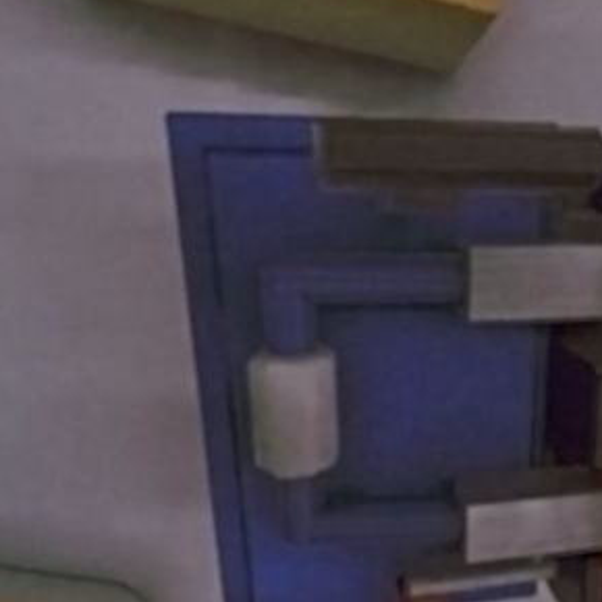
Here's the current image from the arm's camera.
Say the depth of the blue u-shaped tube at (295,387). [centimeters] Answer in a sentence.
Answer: The blue u-shaped tube at (295,387) lies at roughly 11.3 cm from the camera.
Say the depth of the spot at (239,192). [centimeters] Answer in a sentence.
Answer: The spot at (239,192) lies at roughly 12.7 cm from the camera.
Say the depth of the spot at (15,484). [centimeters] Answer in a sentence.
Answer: The spot at (15,484) lies at roughly 24.8 cm from the camera.
